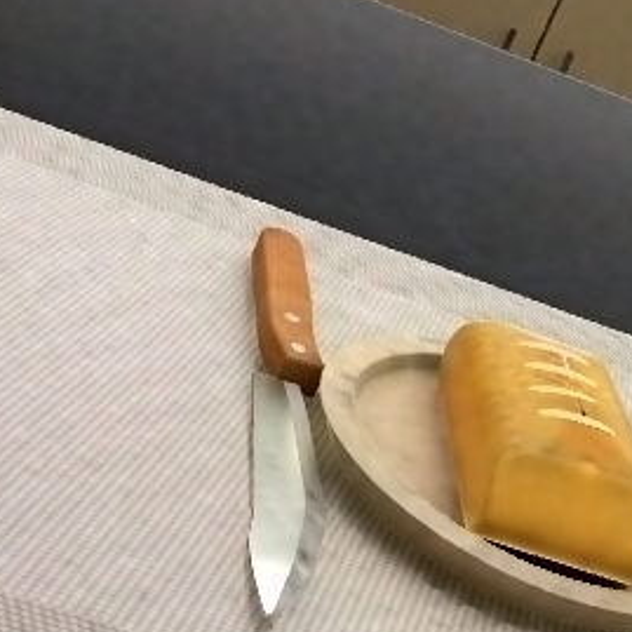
Depth of the orange brown bread seen at column 541, row 454 minus depth of the spot at pixel column 31, row 626 in cm?
7.2 cm
For this image, determine the depth of the spot at pixel column 360, row 287. [cm]
52.0 cm
Has the spot at pixel column 402, row 374 got more than 70 cm of space between it and the camera? True or false?
false
